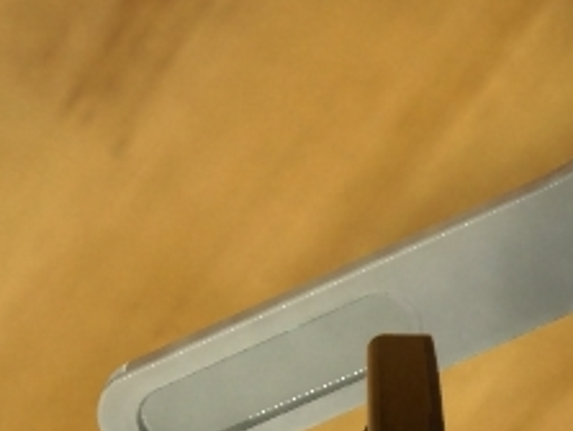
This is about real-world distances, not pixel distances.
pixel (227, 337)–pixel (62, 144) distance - 67 millimetres
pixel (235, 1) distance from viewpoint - 238 millimetres
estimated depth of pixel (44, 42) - 241 millimetres
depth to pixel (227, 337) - 195 millimetres
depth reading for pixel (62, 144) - 247 millimetres
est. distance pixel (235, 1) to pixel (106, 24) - 22 millimetres
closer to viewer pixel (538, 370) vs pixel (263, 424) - pixel (263, 424)
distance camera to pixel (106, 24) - 240 millimetres
